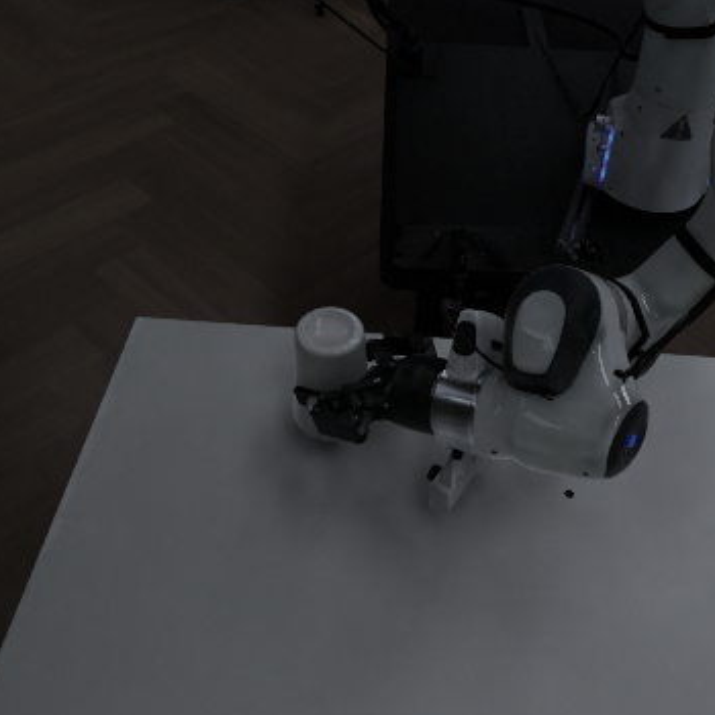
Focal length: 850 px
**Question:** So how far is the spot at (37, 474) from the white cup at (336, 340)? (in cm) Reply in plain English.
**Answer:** About 116.9 cm apart.

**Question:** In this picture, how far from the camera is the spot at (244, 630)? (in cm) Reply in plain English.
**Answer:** Its depth is about 77.7 cm.

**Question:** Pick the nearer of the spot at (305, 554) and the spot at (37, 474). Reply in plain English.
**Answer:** the spot at (305, 554)

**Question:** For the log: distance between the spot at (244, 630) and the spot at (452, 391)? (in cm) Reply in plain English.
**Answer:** approx 28.8 cm

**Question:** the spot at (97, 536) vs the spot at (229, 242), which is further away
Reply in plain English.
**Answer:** The spot at (229, 242) is further away.

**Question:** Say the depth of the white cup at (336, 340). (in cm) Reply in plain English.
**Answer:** It's roughly 83.6 cm from the lens.

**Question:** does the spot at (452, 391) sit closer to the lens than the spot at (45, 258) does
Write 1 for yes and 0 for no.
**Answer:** 1

